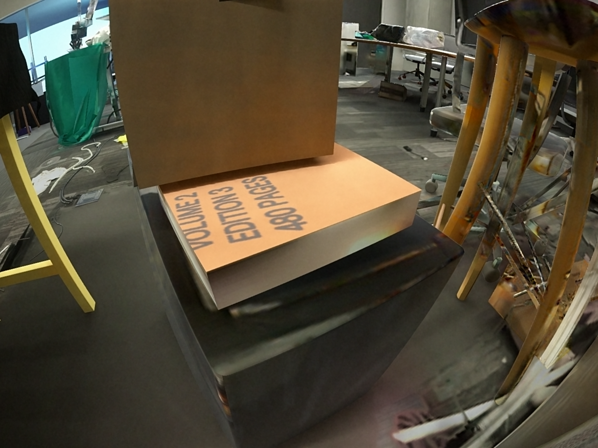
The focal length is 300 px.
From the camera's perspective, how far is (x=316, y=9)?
0.23m

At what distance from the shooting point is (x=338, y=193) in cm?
29.4

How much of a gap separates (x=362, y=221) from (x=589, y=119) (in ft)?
1.28

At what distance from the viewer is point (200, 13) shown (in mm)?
205

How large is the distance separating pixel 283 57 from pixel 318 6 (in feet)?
0.21

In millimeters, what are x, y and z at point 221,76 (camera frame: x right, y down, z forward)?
(-72, -138, 247)

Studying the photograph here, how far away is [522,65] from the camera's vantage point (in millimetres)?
296

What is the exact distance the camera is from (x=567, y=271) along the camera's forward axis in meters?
0.37

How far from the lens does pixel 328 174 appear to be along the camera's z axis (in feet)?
1.06

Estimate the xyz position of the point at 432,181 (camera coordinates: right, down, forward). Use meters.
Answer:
(0.660, -0.209, 1.346)

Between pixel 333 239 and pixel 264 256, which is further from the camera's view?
pixel 333 239

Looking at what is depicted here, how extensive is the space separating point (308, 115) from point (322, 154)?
0.05 metres

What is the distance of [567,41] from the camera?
20.9cm

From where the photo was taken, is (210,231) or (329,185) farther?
(329,185)

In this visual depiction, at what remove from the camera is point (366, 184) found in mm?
310

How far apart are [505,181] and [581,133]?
0.31m

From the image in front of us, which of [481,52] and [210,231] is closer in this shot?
[210,231]

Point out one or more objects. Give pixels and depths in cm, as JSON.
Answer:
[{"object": "stool", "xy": [514, 32], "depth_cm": 26.8}, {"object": "cream ridged strip", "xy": [572, 319], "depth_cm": 52.4}]
